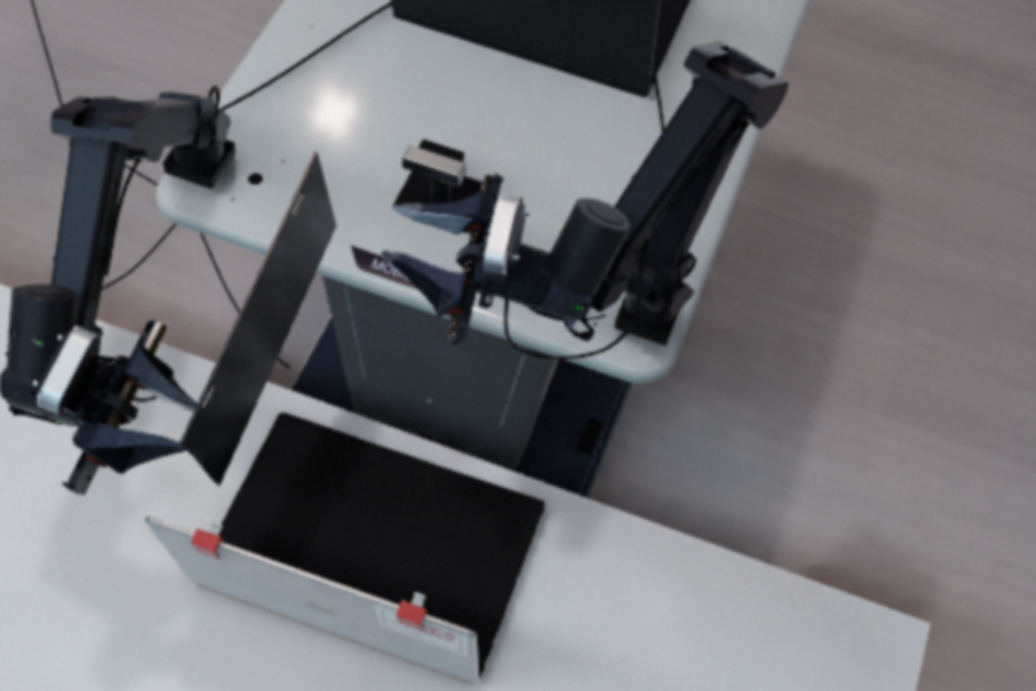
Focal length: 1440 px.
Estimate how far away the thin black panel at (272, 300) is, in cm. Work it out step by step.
True span ≈ 29.9 cm
Edges: (199, 464), (325, 183)
Apparent span = sqrt((325 - 199)^2 + (464 - 183)^2) = 308 px
Distance from the camera = focal length * true span / apparent span = 1440 * 29.9 / 308 = 139.8 cm
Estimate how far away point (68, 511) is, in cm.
157.7
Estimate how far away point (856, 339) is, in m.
2.714
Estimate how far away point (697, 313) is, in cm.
271.6
